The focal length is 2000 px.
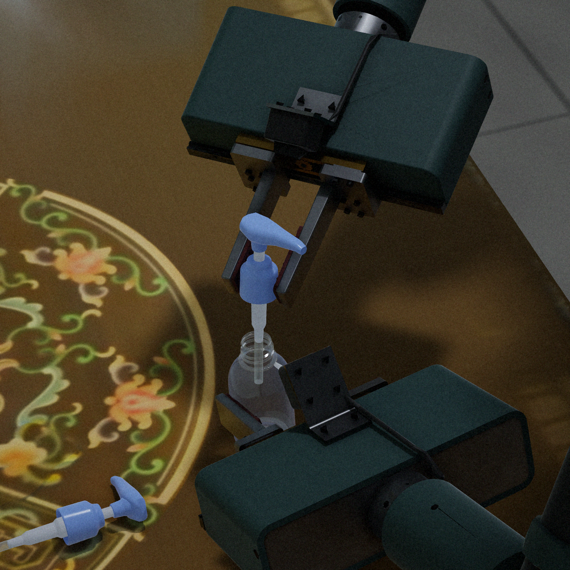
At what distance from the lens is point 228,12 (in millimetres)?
1113

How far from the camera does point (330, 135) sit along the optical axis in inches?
41.77

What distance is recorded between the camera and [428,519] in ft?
3.022

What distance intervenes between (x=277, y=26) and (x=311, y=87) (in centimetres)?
4.6

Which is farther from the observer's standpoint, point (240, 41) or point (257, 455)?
point (240, 41)

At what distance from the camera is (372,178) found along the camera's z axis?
3.490 feet

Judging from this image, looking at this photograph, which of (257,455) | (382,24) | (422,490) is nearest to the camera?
(422,490)

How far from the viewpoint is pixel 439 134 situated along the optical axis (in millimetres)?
1047

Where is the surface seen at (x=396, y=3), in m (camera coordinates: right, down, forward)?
(0.061, -0.155, 1.097)

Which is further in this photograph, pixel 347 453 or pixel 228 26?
pixel 228 26

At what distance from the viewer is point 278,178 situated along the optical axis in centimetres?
107.7

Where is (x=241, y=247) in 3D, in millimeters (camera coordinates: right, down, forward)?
(-23, -20, 1055)

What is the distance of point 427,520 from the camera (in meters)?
0.921

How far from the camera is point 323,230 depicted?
3.492ft

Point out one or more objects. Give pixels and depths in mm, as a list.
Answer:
- blue pump cap (252, 291): 1043 mm

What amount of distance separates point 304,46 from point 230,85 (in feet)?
0.151

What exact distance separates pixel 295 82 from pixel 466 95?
0.094 meters

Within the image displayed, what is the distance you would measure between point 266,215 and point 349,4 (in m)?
0.133
